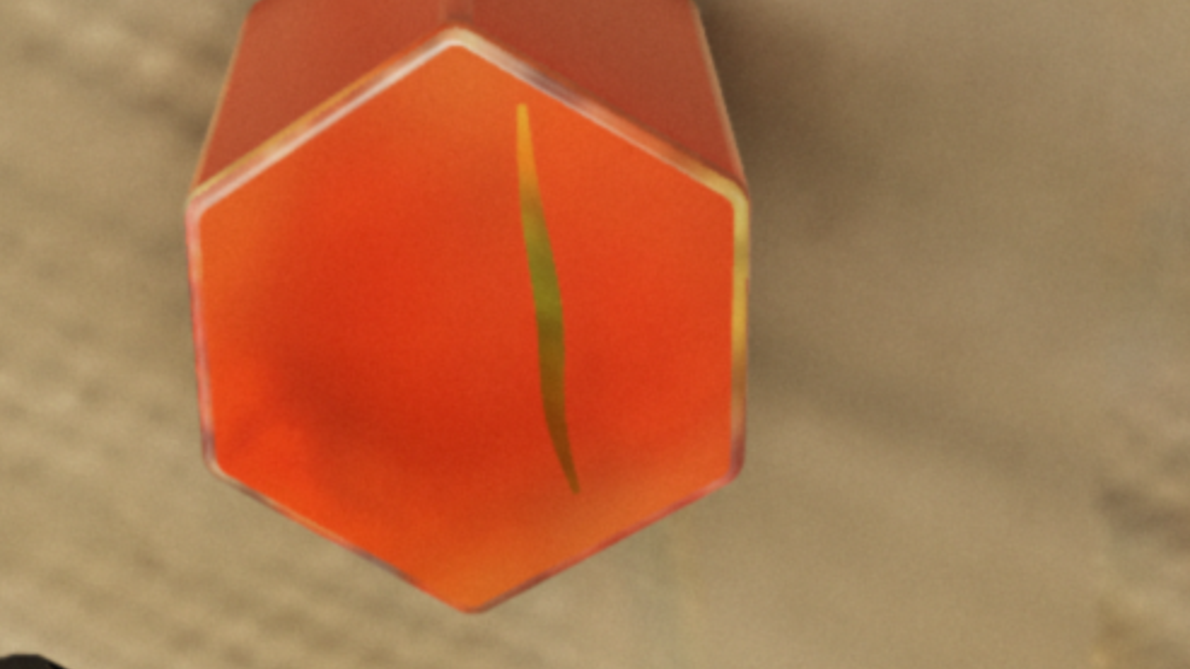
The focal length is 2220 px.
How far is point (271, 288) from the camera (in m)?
0.145
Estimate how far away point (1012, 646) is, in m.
0.206
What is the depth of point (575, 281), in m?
0.144
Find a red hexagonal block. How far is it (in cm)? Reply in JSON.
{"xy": [529, 112], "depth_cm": 13.9}
